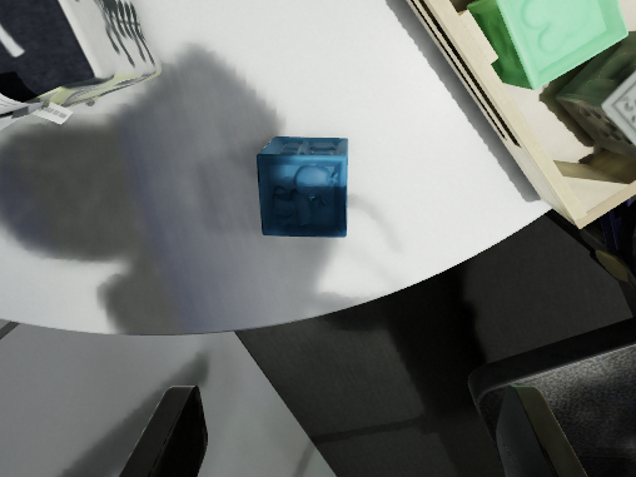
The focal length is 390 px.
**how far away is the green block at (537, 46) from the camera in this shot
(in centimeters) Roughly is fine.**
21

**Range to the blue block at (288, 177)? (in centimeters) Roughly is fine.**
24

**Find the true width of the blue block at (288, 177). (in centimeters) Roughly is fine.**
5

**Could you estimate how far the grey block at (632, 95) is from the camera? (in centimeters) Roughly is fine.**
21

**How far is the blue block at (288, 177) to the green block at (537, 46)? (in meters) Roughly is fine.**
0.16

